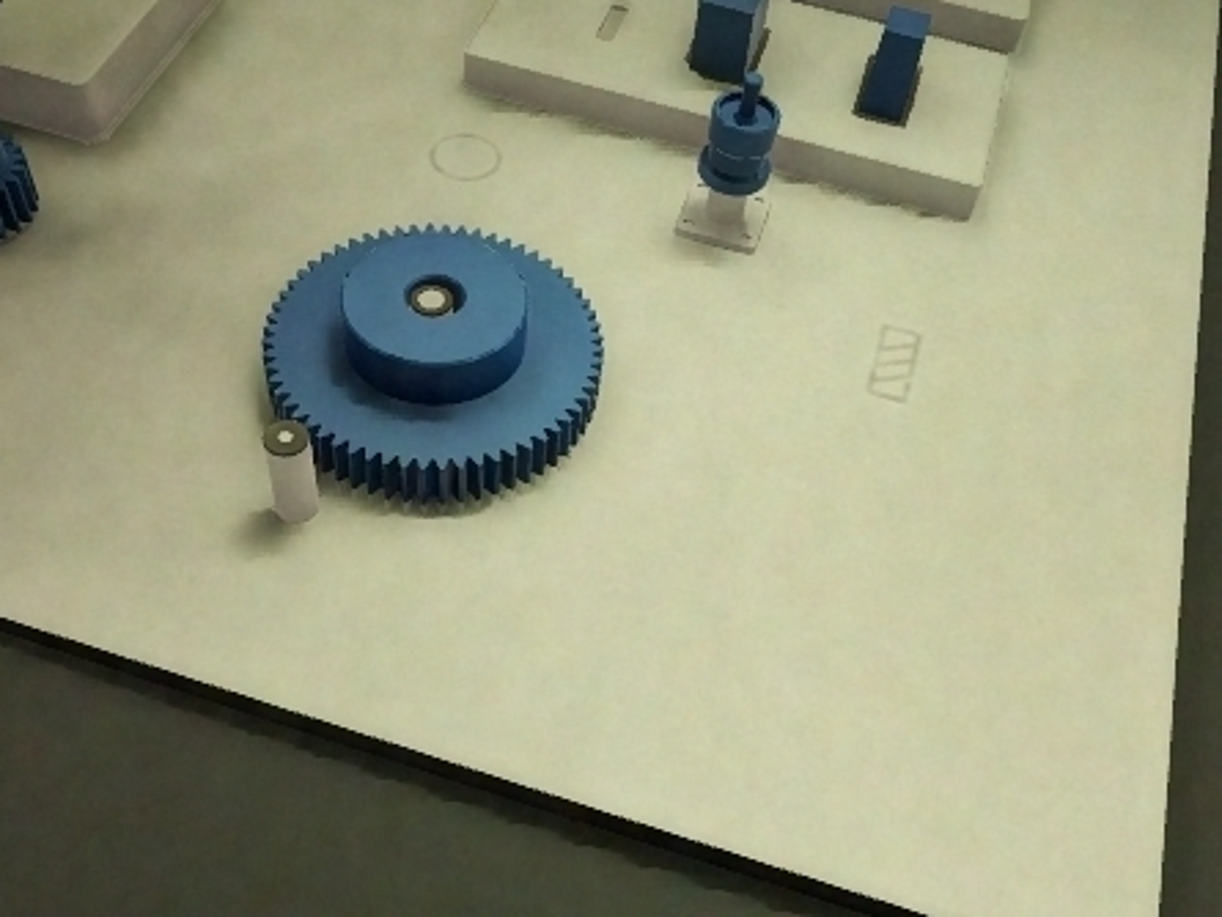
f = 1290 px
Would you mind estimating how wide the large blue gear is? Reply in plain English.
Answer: The width across the large blue gear works out to 6.2 centimeters.
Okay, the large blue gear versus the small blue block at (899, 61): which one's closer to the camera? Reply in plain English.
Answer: Depth-wise, of the large blue gear and the small blue block at (899, 61), the nearer is the large blue gear.
